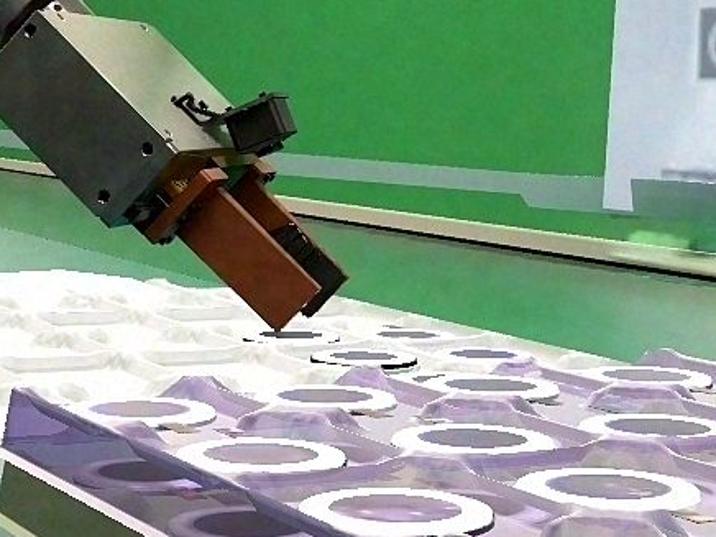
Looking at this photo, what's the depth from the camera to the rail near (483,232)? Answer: From where the picture was taken, the rail near (483,232) is about 152 cm away.
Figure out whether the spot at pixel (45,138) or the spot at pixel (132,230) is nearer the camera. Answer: Looking at the spot at pixel (132,230) and the spot at pixel (45,138), what sits nearer the lens is the spot at pixel (45,138).
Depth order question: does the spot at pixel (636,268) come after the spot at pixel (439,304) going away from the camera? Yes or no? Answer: yes
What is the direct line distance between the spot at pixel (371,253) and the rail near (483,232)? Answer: Going straight from the spot at pixel (371,253) to the rail near (483,232) covers 10 cm.
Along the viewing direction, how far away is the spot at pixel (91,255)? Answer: The spot at pixel (91,255) lies at roughly 140 cm from the camera.
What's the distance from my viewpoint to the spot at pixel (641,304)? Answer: The depth of the spot at pixel (641,304) is 114 cm.
